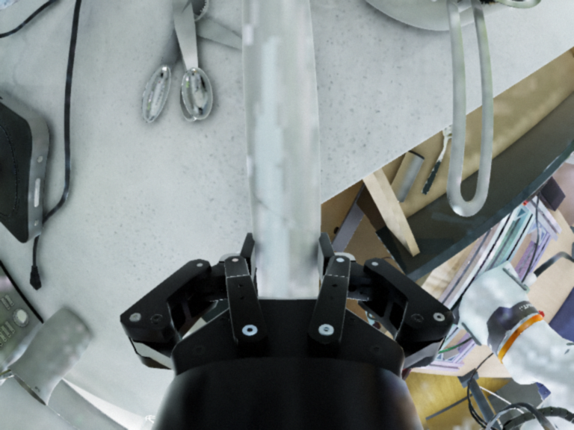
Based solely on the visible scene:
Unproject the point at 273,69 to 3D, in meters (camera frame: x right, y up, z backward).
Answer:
(-0.007, 0.072, -0.110)

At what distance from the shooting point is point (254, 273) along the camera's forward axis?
16.0 centimetres

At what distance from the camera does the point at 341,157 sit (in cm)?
21.0

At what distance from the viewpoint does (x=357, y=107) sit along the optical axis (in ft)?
0.64

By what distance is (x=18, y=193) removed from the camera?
0.18 m

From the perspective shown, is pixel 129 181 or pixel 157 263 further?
pixel 157 263

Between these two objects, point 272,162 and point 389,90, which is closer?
point 272,162

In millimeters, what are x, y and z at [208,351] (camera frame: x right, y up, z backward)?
(-27, -46, -75)

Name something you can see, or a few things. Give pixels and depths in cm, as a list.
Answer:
- metal utensils (189, 10): 15.5 cm
- metallic cylinder (407, 169): 35.2 cm
- metal pot (438, 20): 13.1 cm
- spoon (446, 134): 35.3 cm

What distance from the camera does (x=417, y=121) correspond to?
0.20m

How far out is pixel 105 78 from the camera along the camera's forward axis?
181 mm

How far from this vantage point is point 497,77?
0.17 meters

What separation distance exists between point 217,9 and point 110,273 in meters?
0.31

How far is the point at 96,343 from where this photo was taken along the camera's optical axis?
1.032 ft

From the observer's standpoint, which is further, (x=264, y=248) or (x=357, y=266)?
(x=264, y=248)

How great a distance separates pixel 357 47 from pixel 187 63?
0.14 m

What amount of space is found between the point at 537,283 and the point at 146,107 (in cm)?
96.3

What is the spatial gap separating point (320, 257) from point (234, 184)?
0.353 ft
